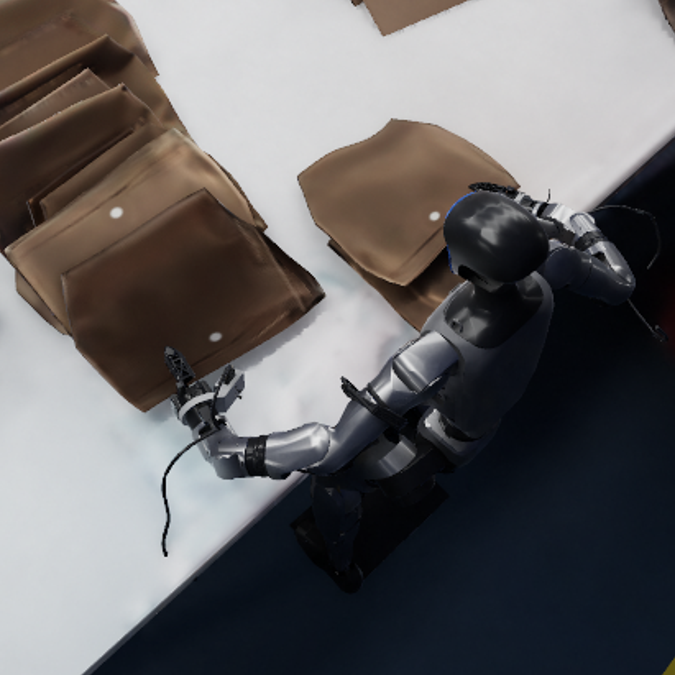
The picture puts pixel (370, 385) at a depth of 1.39 m.
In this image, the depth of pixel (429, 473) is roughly 1.72 m.
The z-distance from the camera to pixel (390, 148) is 1.92 m.
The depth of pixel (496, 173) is 1.89 m.
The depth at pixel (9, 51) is 1.79 m.
